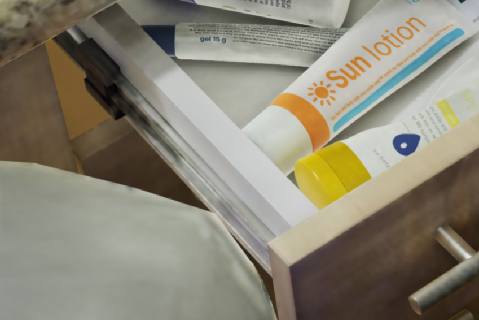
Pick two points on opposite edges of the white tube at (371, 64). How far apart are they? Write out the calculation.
Real size ≈ 4.2 cm
Opposite edges: (343, 34), (396, 90)
Size in pixels = √((396 - 343)² + (90 - 34)²) = 77 px
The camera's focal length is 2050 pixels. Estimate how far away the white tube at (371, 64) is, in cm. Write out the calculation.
Depth = focal length · real size / size in pixels = 2050 · 4.2 / 77 = 111.8 cm
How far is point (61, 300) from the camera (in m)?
0.457
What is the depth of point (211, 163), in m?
1.039
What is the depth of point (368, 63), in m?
1.087
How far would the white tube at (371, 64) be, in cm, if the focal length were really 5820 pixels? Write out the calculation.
Depth = focal length · real size / size in pixels = 5820 · 4.2 / 77 = 317.5 cm
